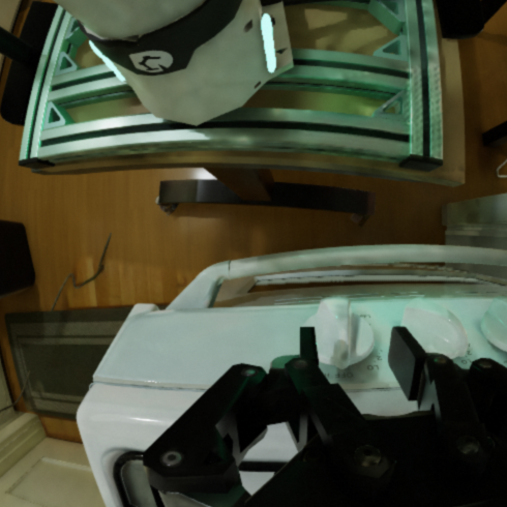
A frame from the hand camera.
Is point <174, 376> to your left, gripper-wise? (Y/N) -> Y
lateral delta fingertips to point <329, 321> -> 0.7 cm to the left.
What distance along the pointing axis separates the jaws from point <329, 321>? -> Roughly 4.7 cm ahead of the tips.
